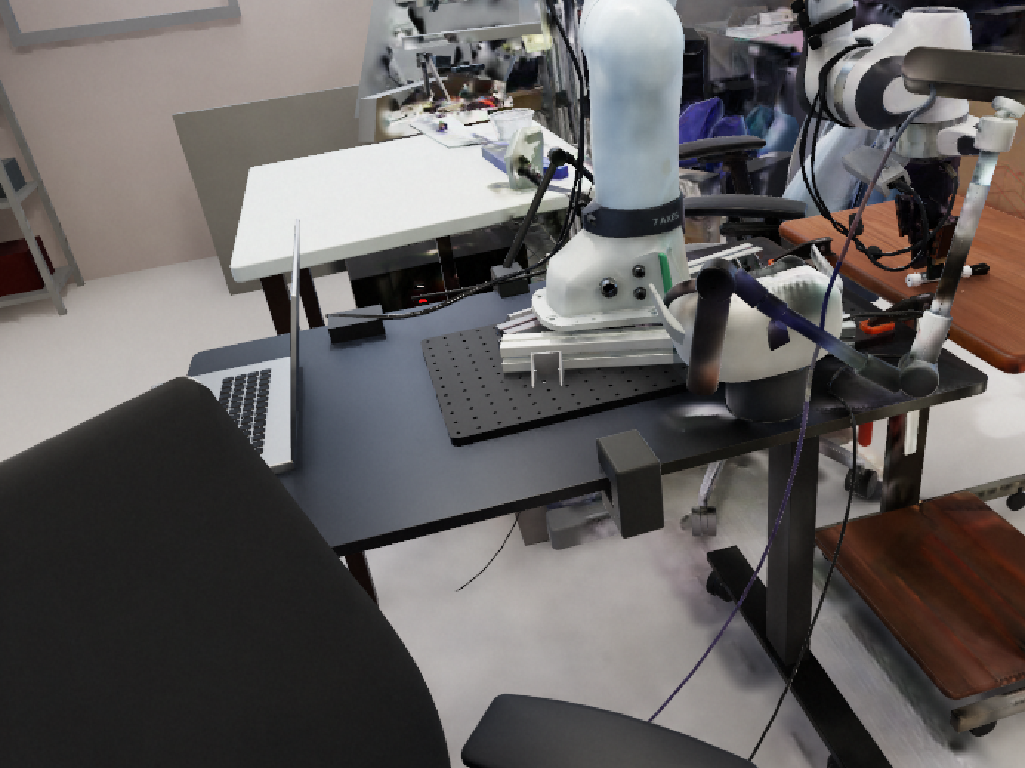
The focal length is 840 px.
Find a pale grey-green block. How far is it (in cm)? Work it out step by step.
Position in the image: (516, 162)
Edges: (524, 127), (524, 189)
Size in the image = 189 − 127 = 62 px
Physical size ≈ 11.7 cm
Distance = focal length × physical size ÷ size in the image = 840 × 11.7 ÷ 62 = 158.5 cm
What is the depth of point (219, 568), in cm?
54.4
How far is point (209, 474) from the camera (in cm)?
53.7
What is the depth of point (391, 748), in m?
0.661
